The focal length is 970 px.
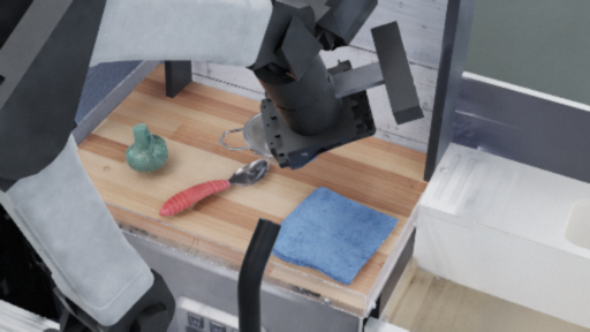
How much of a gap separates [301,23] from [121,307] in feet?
0.851

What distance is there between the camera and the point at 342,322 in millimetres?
1009

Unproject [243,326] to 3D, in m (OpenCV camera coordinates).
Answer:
(-0.031, 0.096, 0.580)

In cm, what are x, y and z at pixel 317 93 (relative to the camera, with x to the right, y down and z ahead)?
(1.9, -6.2, 83.6)

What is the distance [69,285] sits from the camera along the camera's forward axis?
2.365 ft

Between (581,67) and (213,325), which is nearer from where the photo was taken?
(213,325)

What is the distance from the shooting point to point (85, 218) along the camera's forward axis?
679 millimetres

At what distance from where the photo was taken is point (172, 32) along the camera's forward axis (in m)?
0.658

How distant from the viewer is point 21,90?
0.548m

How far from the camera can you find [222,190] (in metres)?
1.061

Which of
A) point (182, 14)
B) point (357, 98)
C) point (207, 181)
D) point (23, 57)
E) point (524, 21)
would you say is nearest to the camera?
point (23, 57)

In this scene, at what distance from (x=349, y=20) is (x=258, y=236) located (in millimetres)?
322

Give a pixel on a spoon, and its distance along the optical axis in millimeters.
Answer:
[252,176], 1084 millimeters

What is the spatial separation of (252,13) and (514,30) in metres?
1.003

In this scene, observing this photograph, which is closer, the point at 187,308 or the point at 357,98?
the point at 357,98

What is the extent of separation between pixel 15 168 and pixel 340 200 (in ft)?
1.729

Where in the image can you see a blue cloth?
(324, 228)

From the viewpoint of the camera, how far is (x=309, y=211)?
1.039m

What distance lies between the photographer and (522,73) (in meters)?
1.664

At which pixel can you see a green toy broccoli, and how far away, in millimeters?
(149, 149), 1068 millimeters
